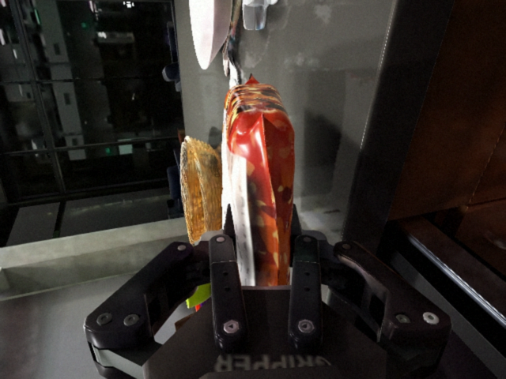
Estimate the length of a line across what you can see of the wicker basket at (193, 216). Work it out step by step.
True size ~ 3.3 cm
Edges: (181, 193), (200, 191)
Apparent size = sqrt((200 - 181)**2 + (193 - 191)**2) = 19 px
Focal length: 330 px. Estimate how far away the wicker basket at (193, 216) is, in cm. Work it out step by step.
Distance = focal length * true size / apparent size = 330 * 3.3 / 19 = 57.3 cm
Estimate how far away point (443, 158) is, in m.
0.286
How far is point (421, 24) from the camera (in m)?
0.188
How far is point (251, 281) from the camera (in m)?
0.176
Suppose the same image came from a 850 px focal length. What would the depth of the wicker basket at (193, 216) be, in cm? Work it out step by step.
Distance = focal length * true size / apparent size = 850 * 3.3 / 19 = 147.6 cm
